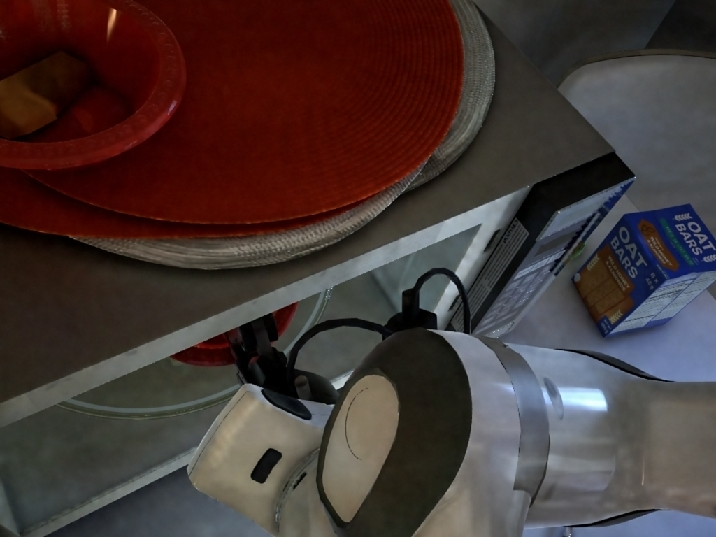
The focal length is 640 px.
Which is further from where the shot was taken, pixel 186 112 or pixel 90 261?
pixel 186 112

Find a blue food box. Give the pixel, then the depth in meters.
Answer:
(624,291), 0.728 meters

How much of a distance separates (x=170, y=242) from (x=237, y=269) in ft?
0.140

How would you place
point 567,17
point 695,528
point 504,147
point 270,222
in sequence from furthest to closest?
point 567,17, point 695,528, point 504,147, point 270,222

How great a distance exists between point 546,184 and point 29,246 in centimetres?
35.8

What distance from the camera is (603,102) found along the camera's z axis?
1.059m

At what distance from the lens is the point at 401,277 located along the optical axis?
2.155 ft

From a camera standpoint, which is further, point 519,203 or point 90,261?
point 519,203

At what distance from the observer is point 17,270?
0.370m

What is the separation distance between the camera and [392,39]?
50.4 centimetres

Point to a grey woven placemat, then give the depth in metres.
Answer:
(295, 247), 0.401 metres

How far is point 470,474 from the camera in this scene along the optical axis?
266 millimetres

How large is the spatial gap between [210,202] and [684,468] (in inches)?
11.56

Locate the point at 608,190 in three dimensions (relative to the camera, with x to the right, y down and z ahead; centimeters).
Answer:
(19.4, -6.0, 49.2)

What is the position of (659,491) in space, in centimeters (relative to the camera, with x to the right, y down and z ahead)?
(14.4, 10.7, 30.4)

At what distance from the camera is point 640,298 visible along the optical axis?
706mm

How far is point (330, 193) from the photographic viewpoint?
0.417m

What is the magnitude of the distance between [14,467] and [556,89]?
1.846 ft

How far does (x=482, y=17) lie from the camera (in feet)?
1.898
